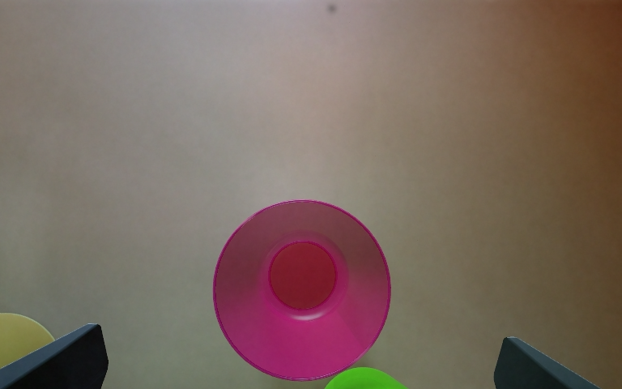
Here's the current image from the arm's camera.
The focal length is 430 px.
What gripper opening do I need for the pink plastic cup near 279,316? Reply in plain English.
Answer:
Maybe 8.0 cm.
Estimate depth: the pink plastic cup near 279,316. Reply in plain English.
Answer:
25.9 cm or so.
